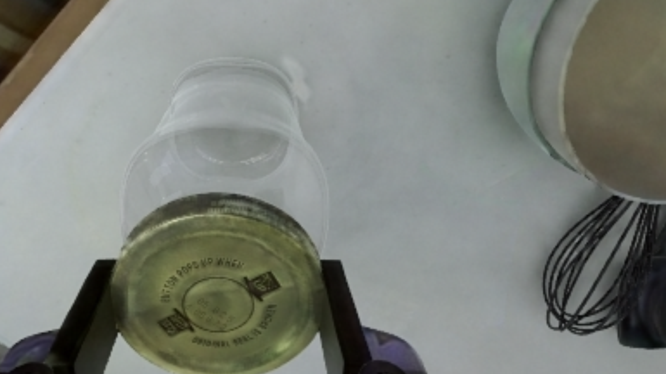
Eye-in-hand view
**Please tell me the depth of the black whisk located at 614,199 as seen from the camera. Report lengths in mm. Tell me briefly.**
The distance from the camera to the black whisk located at 614,199 is 353 mm.

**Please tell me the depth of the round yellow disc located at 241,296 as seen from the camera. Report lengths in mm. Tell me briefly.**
The distance from the camera to the round yellow disc located at 241,296 is 121 mm.

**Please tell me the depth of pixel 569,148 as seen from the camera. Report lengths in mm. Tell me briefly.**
The distance from the camera to pixel 569,148 is 221 mm.

